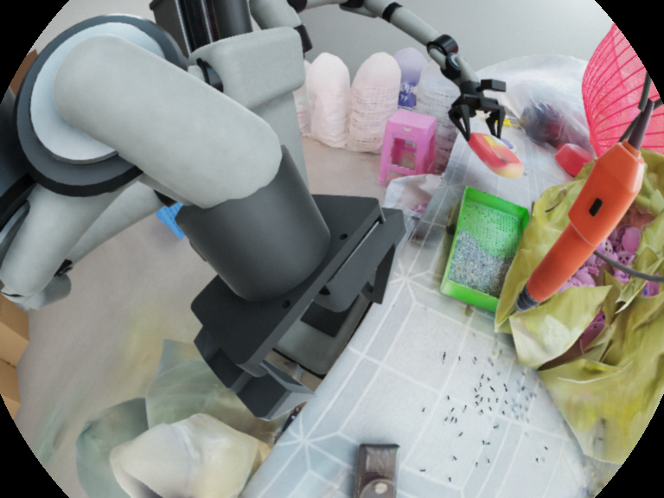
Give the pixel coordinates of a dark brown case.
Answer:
(372, 464)

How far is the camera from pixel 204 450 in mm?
181

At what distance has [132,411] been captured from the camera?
0.497m

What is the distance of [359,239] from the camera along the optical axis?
115mm

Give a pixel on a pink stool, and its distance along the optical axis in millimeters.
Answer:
(413, 124), 1299 millimeters

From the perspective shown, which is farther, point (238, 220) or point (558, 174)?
point (558, 174)

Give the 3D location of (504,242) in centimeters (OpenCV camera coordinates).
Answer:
(32.1, -1.2, 38.7)

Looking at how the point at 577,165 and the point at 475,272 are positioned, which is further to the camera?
the point at 577,165

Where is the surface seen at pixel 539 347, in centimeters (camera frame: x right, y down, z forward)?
(24.3, 11.5, 20.6)

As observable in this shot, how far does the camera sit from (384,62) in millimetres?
1357

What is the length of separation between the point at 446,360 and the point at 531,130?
0.923 meters

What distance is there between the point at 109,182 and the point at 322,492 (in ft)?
1.112

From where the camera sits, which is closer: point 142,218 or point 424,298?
point 142,218

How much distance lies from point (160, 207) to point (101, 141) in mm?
274

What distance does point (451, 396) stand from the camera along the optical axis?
25.7 cm

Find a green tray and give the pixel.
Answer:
(482,214)

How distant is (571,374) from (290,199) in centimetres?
36.0

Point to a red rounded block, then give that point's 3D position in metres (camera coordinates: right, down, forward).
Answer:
(510, 168), at (0.333, -0.151, 0.365)

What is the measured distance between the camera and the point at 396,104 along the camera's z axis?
1.640m

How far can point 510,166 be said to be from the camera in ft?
1.196

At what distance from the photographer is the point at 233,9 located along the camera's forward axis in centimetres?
23.8
